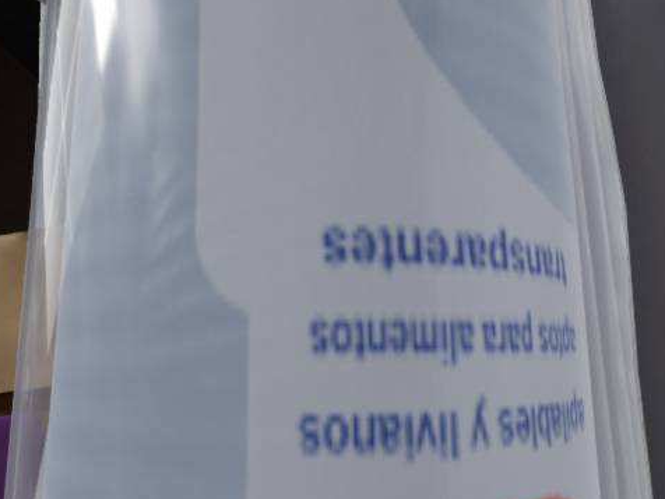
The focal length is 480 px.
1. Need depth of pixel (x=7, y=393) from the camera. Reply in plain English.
It's roughly 12.6 in from the lens.
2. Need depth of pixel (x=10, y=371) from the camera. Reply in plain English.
It's roughly 12.4 in from the lens.
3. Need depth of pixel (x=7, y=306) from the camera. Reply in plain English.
It's roughly 12.7 in from the lens.
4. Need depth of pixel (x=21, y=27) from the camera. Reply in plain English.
It's roughly 42.1 in from the lens.
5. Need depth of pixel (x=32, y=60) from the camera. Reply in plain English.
It's roughly 46.0 in from the lens.
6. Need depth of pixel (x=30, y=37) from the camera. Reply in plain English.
It's roughly 43.2 in from the lens.
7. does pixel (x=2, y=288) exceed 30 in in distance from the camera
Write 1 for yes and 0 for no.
0
